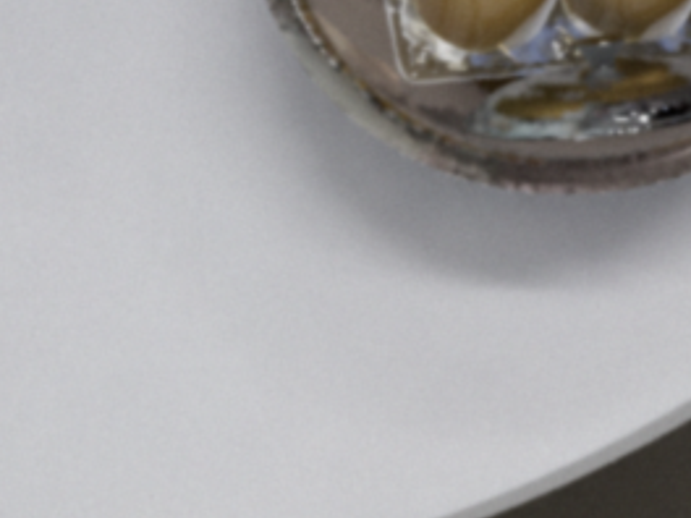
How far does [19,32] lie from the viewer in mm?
740

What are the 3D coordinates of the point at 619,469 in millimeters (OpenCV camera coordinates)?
(179, 138, 1393)

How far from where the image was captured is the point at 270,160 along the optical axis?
2.317 ft

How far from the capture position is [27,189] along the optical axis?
725 mm

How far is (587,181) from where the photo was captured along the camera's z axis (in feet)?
1.959

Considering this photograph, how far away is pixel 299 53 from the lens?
2.061ft

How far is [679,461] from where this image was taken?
1.384m

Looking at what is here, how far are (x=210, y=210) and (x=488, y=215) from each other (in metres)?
0.093

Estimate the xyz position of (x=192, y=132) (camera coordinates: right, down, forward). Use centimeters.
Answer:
(-5.0, -4.2, 71.5)

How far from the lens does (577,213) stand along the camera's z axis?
2.220 ft

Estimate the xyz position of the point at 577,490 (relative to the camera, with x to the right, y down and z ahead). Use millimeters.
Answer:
(152, 152, 1396)

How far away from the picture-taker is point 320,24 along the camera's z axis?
0.633 metres

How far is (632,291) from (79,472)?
0.187m

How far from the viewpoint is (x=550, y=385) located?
26.18 inches

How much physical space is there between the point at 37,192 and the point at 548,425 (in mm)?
191
